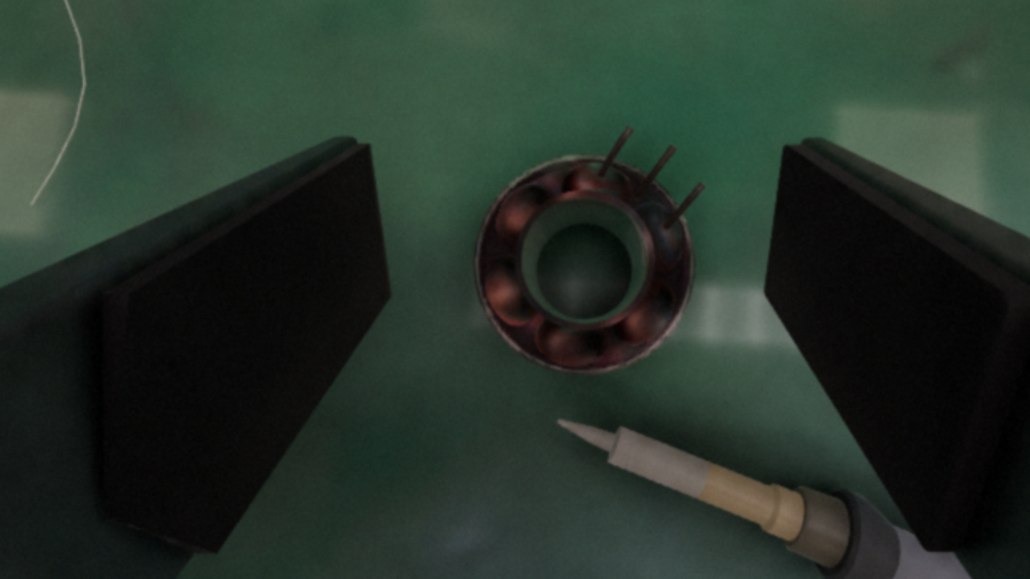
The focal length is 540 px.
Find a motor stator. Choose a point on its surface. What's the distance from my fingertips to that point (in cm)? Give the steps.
Where the fingertips would meet: at (580, 221), depth: about 9.5 cm
Motor stator: at (598, 195), depth: about 10.7 cm
Ahead = object depth - fingertip depth = 10.7 - 9.5 = 1.2 cm
Right of the fingertips: about 0.3 cm
Down from the fingertips: about -0.5 cm
Straight-line distance = sqrt(ahead^2 + right^2 + down^2) = sqrt(1.2^2 + 0.3^2 + (-0.5)^2) = 1.3 cm
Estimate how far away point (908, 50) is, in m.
0.155
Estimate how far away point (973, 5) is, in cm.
15.7
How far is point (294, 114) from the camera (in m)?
0.148
